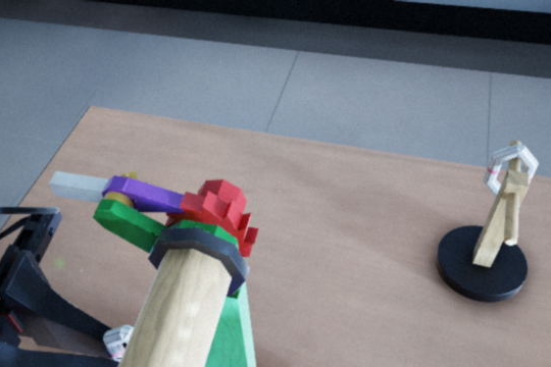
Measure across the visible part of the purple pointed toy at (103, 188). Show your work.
Actual span ~ 5.5 cm
Opposite edges: (51, 178), (180, 203)
Span in the image = sqrt((180 - 51)**2 + (203 - 178)**2) = 131 px
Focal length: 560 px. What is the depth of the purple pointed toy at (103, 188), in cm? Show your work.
Distance from the camera = focal length * actual span / span in the image = 560 * 5.5 / 131 = 23.5 cm
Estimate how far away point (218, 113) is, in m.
1.70
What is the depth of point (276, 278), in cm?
41.5
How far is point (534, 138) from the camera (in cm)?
150.8
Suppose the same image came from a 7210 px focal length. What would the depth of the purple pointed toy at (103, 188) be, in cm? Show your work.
Distance from the camera = focal length * actual span / span in the image = 7210 * 5.5 / 131 = 302.7 cm
